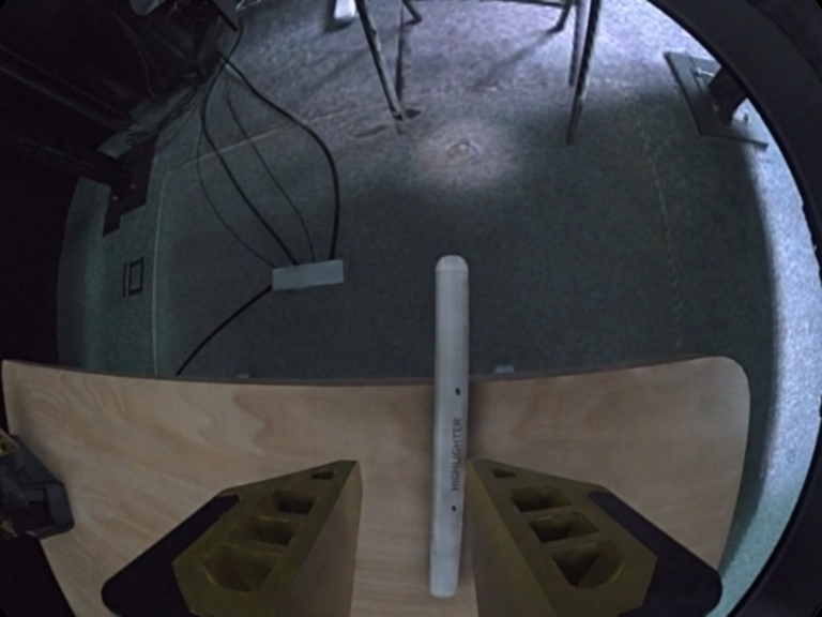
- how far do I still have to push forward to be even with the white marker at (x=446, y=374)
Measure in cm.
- 4.0 cm
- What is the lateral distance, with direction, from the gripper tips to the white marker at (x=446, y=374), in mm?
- 12 mm to the right
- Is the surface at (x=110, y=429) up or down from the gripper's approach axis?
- down
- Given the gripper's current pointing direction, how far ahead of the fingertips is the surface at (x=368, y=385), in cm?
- 5.6 cm
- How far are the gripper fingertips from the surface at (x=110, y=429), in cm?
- 24.0 cm
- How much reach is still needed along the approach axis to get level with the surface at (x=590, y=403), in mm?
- 35 mm
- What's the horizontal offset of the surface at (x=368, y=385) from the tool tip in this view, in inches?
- 0.7 in to the left
